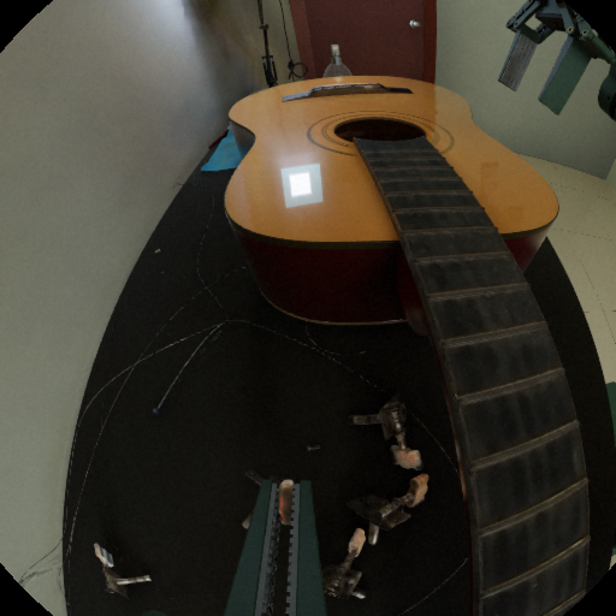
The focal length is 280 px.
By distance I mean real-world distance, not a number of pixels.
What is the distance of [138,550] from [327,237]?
267 mm

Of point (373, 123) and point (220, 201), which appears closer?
point (220, 201)

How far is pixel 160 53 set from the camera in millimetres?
250

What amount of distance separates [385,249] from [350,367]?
0.305ft

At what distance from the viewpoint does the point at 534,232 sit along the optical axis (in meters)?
0.126

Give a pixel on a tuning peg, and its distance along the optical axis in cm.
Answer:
[389, 414], 15.0 cm

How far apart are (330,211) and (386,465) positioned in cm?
16.0

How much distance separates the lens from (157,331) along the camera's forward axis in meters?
0.234

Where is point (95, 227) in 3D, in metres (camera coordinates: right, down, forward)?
(-0.228, -0.086, 0.226)

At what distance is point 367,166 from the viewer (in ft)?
0.553

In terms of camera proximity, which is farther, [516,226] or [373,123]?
[373,123]

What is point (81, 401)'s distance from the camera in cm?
20.2

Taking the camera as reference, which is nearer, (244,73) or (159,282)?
(159,282)

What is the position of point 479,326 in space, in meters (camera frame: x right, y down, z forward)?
(0.067, 0.007, 0.093)

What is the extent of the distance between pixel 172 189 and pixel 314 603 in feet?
1.516

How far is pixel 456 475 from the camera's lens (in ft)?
0.456

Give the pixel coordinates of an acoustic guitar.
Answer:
(350, 229)

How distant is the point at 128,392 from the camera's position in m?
0.202

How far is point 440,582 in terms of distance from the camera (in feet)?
0.322
